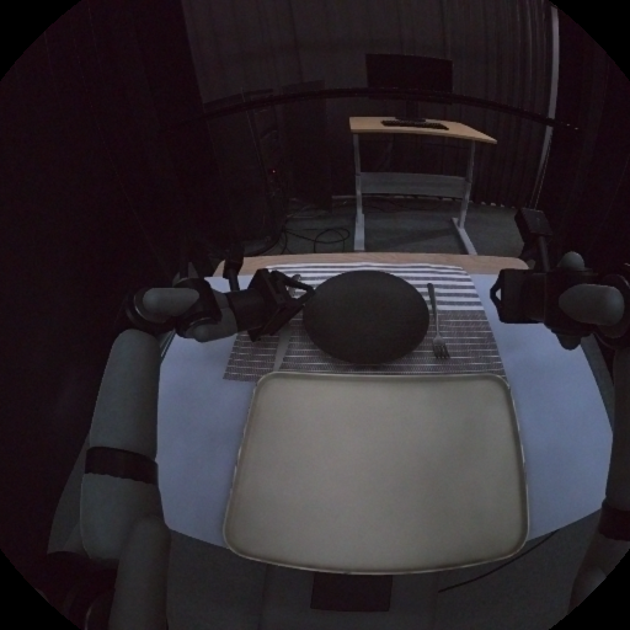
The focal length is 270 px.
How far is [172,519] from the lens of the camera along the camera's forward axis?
25.5 centimetres

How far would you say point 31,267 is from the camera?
26.56 inches

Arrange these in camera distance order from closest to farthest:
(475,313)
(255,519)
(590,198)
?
(255,519) → (475,313) → (590,198)

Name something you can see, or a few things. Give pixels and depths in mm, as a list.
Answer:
- silver fork (438,341): 402 mm
- black round plate (379,330): 425 mm
- beige tray (450,501): 242 mm
- silver table knife (284,337): 445 mm

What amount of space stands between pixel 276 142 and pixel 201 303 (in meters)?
1.890

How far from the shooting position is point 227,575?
1.874 ft

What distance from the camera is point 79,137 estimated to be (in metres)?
0.748

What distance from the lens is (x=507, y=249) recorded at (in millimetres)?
1532

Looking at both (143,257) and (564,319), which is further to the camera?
(143,257)

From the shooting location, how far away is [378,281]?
0.491 metres

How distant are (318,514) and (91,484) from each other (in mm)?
243

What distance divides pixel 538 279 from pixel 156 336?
16.10 inches

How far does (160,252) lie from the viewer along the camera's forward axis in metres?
1.545

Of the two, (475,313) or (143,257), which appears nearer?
(475,313)

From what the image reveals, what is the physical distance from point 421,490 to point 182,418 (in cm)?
35.2

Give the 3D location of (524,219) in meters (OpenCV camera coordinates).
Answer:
(0.248, -0.113, 0.238)

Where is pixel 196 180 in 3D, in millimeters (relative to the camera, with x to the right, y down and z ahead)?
(-742, -842, 1434)

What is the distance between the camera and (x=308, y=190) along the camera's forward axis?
1.940 m
